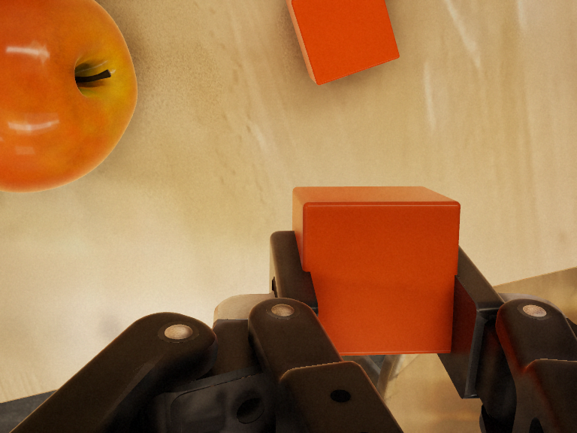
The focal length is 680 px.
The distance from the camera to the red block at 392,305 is 0.14 m.
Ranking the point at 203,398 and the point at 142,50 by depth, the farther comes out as the point at 142,50.
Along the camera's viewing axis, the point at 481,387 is 0.13 m out.
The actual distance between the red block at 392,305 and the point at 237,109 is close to 0.19 m.
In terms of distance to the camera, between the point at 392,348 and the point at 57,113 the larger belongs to the point at 57,113.
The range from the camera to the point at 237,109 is 0.31 m.
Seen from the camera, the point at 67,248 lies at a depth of 0.32 m.
